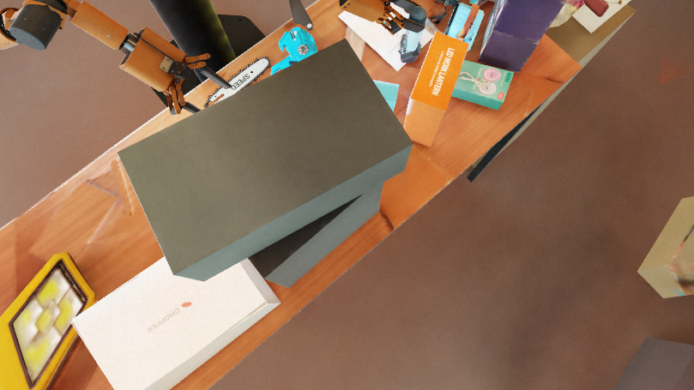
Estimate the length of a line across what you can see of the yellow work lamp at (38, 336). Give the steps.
True size ~ 16.1 cm
Opposite edges: (1, 315), (68, 354)
Size in the image = sqrt((68 - 1)**2 + (354 - 315)**2) = 78 px
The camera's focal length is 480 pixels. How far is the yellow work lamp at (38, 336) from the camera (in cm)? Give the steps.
Depth = focal length * true size / size in the image = 480 * 16.1 / 78 = 99.1 cm
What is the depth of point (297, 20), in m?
1.11
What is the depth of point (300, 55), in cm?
111.0
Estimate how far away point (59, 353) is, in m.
0.96
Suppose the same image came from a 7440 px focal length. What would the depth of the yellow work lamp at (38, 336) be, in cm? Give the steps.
Depth = focal length * true size / size in the image = 7440 * 16.1 / 78 = 1535.7 cm
